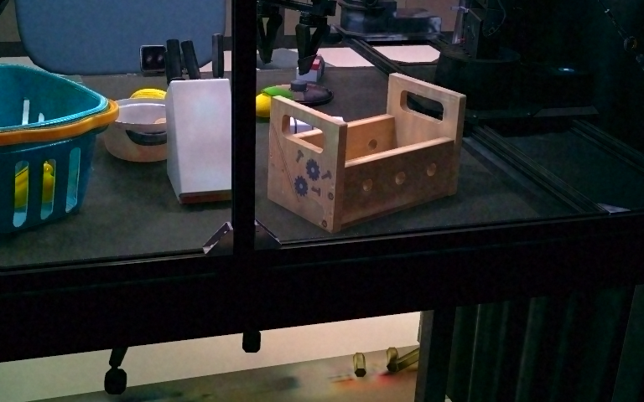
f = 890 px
Between the wooden box near column 371, row 167 and point column 571, row 181, the greater distance from the camera belongs to point column 571, row 181.
A straight line from the toy kitchen knife near column 195, row 72 to the wooden box near column 371, row 167 would be 0.244 m long.
Point column 173, row 131 is farther from the camera than point column 262, row 240 by 0.151 m.
